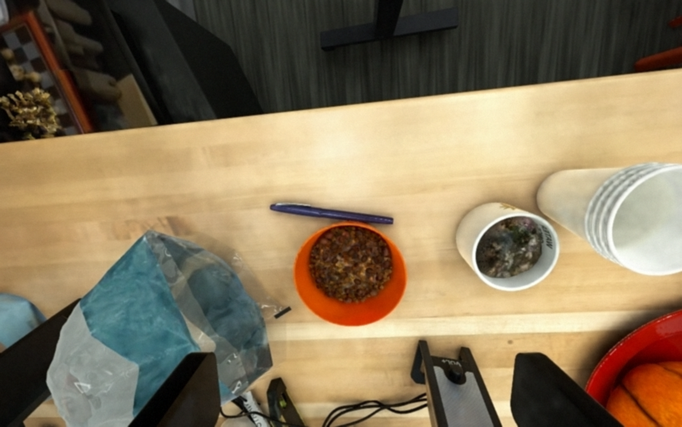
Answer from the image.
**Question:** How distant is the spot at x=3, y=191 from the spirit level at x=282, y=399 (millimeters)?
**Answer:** About 450 mm

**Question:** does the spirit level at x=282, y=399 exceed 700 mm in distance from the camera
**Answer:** No

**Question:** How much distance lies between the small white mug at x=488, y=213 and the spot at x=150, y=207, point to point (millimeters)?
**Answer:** About 391 mm

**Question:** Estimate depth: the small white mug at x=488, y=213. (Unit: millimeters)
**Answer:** About 282 mm

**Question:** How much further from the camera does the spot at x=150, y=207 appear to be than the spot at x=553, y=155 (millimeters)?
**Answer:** About 50 mm

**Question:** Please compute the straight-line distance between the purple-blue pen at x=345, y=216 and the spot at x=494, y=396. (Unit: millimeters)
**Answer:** About 321 mm

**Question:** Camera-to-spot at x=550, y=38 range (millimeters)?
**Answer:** About 1125 mm

